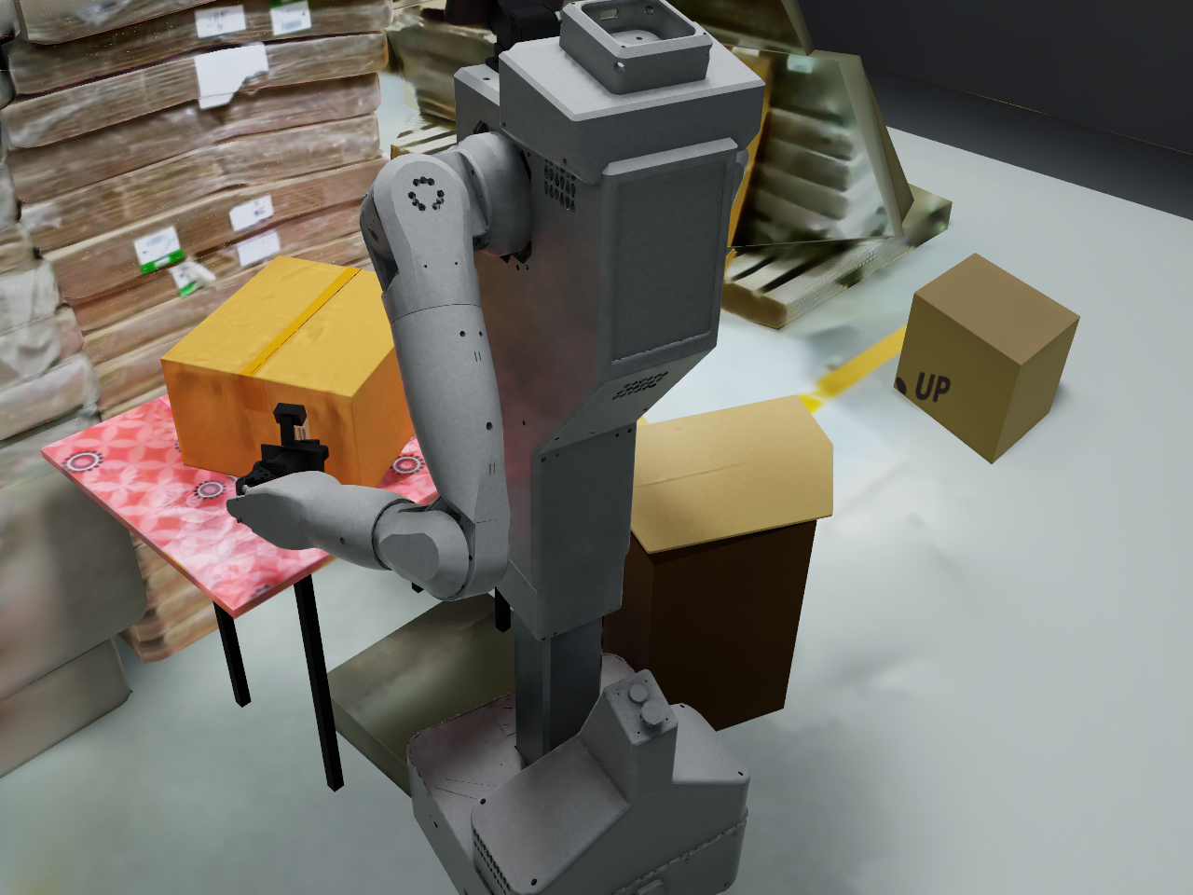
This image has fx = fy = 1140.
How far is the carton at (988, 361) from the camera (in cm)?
361.7
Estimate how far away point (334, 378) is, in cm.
190.6
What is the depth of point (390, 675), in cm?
254.7
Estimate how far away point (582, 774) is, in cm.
191.0
